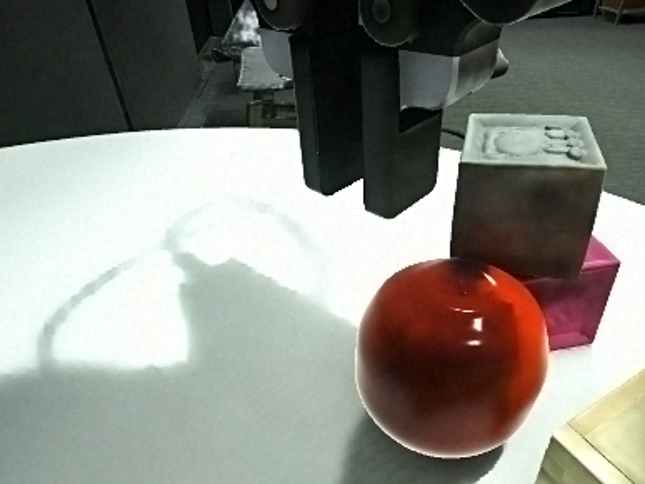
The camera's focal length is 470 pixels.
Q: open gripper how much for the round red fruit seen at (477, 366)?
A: 71 millimetres.
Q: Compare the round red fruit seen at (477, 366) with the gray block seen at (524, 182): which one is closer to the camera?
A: The round red fruit.
